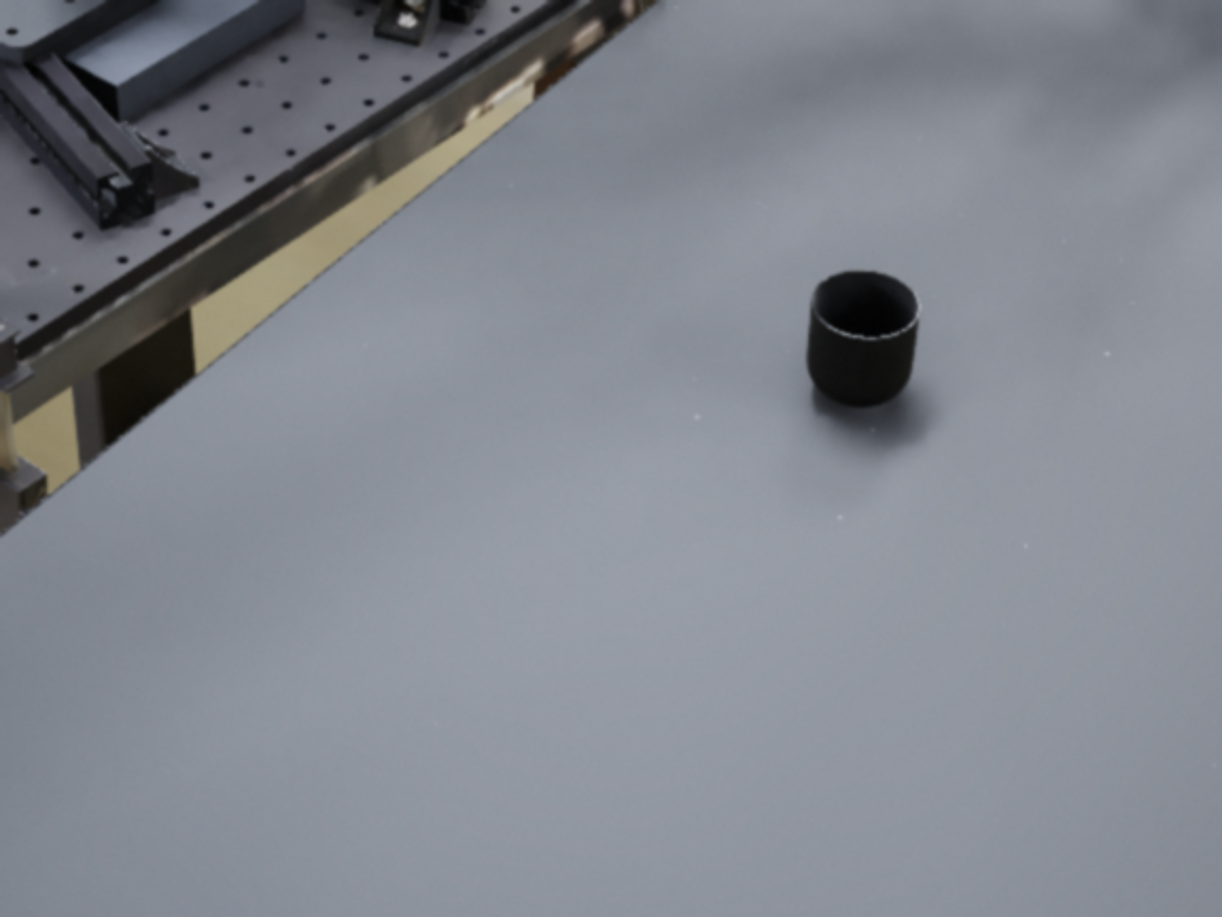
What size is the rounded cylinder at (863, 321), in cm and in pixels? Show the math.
Physical span ≈ 6.8 cm
Endpoints: (856, 407), (868, 269)
Span in pixels = √((868 − 856)² + (407 − 269)²) = 139 px
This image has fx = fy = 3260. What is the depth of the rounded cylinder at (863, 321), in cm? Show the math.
Depth = focal length × physical span / span in pixels = 3260 × 6.8 / 139 = 159.5 cm
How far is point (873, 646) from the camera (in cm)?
145.7
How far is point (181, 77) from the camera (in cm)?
170.1
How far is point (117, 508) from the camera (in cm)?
148.8
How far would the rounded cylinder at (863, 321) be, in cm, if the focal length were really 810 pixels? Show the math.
Depth = focal length × physical span / span in pixels = 810 × 6.8 / 139 = 39.6 cm
